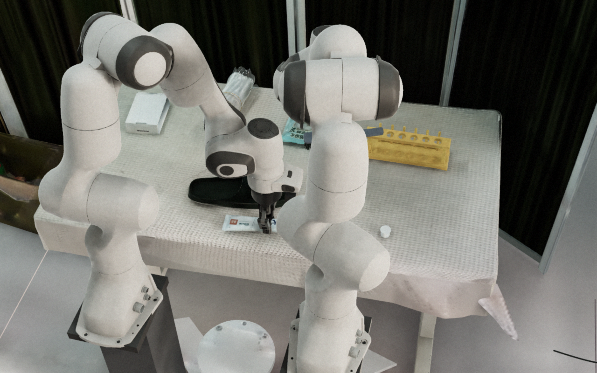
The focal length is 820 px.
Please report the distance between the lens and the white toothpaste tube at column 231, row 222. Roughly is fine. Write numbers in words.
=> two hundred ten centimetres
The spot at pixel column 203, row 108 vs the spot at pixel column 177, row 339, which is nearer the lens?
=> the spot at pixel column 203, row 108
i need the depth for the spot at pixel column 115, row 276
Roughly is fine. Write numbers in words.
=> one hundred eighty-three centimetres
which one closer to camera, the spot at pixel column 348, row 165 or the yellow test tube rack at column 419, row 153?
=> the spot at pixel column 348, row 165
Distance of the white box at column 144, row 105 from the lens? Roughly is fine. Write numbers in words.
=> two hundred thirty-eight centimetres
the depth at the spot at pixel column 140, row 308? Roughly is fine. Write numbers in words.
=> one hundred eighty-six centimetres
